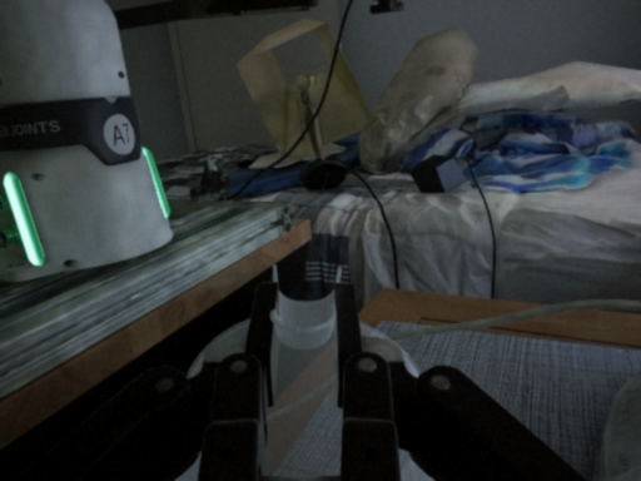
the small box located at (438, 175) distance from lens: 1.10 m
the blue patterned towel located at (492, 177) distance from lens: 1.14 m
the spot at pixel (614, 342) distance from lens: 0.51 m
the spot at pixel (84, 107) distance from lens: 0.41 m
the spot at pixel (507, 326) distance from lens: 0.56 m
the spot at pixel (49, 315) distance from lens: 0.36 m
